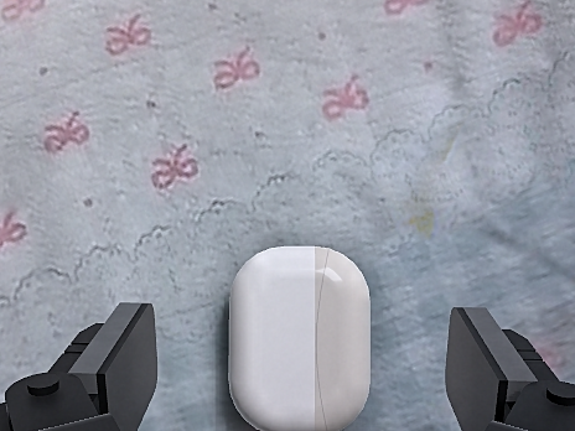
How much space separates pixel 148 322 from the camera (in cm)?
14.5

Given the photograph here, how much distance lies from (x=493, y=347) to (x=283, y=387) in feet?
0.259

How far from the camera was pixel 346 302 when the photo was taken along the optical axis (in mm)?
191

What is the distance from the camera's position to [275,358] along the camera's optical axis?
0.620 ft

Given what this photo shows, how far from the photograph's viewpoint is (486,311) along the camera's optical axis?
14.2cm

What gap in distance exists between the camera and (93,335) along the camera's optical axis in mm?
139

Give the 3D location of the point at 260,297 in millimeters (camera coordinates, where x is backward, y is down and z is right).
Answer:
(-191, 24, -8)

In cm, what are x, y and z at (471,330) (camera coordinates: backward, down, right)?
(-13.2, 2.3, 3.7)

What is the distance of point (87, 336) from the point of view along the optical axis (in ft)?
0.453

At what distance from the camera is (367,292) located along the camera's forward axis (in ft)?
0.646

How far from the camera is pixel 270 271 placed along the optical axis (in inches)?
7.58

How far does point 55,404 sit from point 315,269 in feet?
0.335

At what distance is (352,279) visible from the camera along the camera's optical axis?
193mm

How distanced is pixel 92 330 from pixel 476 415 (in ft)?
0.266

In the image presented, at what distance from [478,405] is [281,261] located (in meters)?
0.083

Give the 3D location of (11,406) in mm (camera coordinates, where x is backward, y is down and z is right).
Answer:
(-100, 30, -43)
